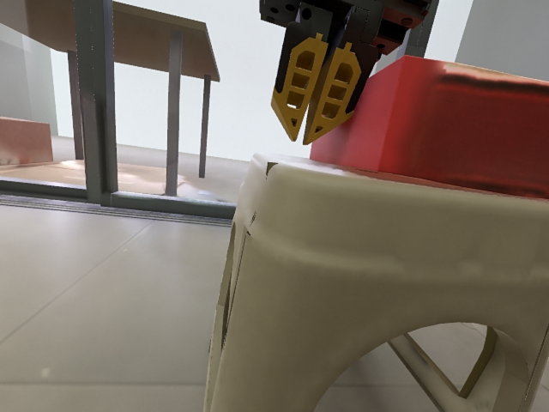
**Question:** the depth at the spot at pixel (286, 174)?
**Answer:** 11.5 cm

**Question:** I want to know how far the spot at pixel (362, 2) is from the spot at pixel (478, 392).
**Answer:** 33.0 cm

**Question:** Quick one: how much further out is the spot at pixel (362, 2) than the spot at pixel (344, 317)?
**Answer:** 2.3 cm

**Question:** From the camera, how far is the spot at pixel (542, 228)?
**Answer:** 12.4 cm

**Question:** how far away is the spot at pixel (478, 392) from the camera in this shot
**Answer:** 21.1 cm

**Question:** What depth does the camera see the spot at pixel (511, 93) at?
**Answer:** 11.9 cm

